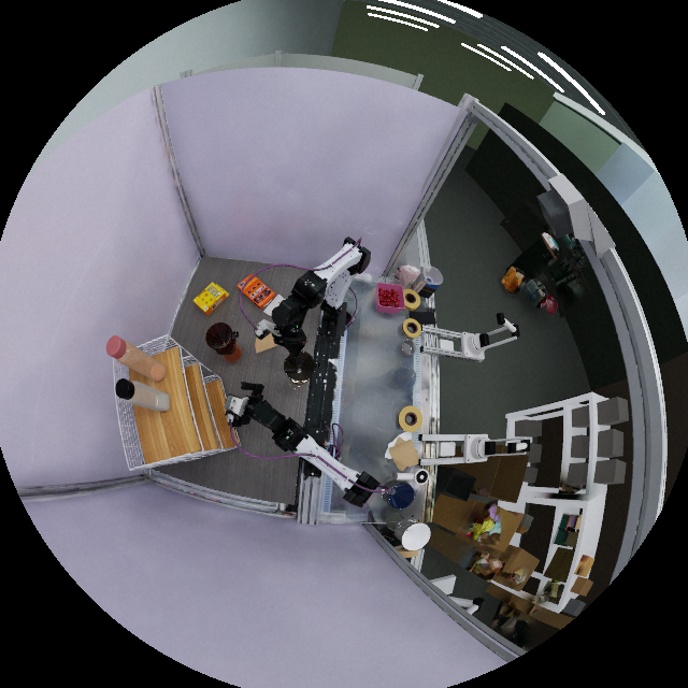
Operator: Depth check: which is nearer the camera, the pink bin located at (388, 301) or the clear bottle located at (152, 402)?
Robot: The clear bottle.
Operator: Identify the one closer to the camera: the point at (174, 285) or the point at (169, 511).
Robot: The point at (169, 511).
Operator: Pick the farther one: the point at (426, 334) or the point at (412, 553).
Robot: The point at (426, 334).
